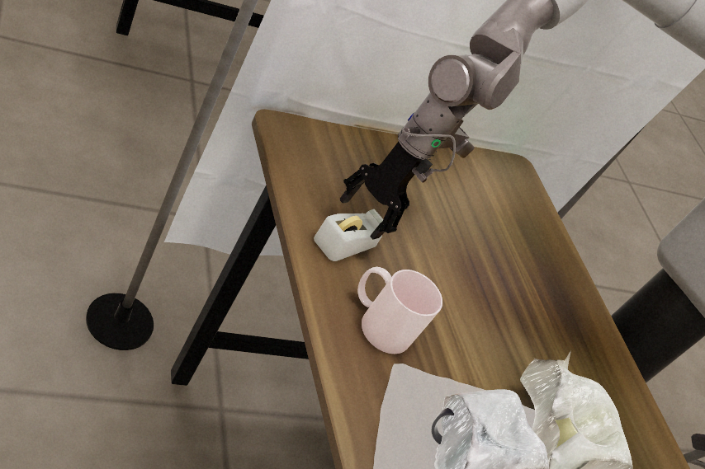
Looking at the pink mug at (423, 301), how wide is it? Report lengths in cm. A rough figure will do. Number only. 12
